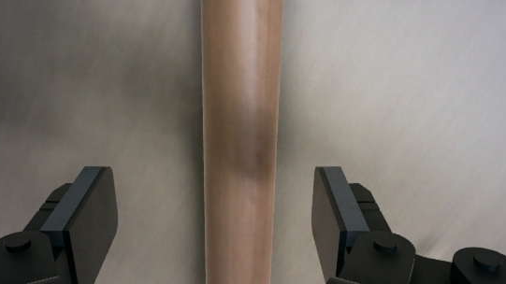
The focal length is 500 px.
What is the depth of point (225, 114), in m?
0.153
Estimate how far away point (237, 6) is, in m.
0.139
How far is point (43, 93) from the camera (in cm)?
17.5
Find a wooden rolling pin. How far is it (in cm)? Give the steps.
Position in the image: (226, 115)
Opposite edges: (203, 168), (275, 168)
Size in pixels = 275 − 203 = 72 px
Real size ≈ 2.4 cm
Depth = focal length × real size / size in pixels = 500 × 2.4 / 72 = 16.7 cm
